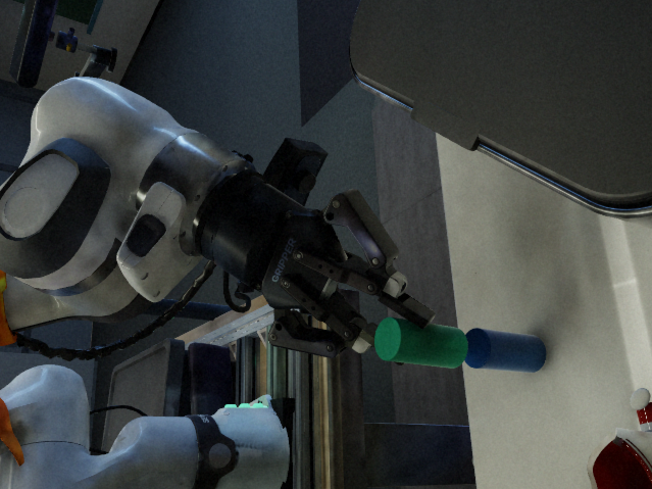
For the surface at (430, 407) versus the cylindrical block at (505, 352), closer to the camera is the cylindrical block at (505, 352).
The distance from the camera to the surface at (586, 321) is 445 mm.
Between the surface at (430, 407) and the cylindrical block at (505, 352), the distance is 1428 mm.
The surface at (586, 321) lies at a distance from the green cylinder at (427, 344) of about 126 mm.
Measured from the camera, the surface at (205, 308) is 1336 mm away.
The straight-line distance between the surface at (332, 383) and the surface at (485, 126) is 740 mm.
Measured in 3D, the distance from the surface at (205, 308) to the surface at (33, 458) is 624 mm.
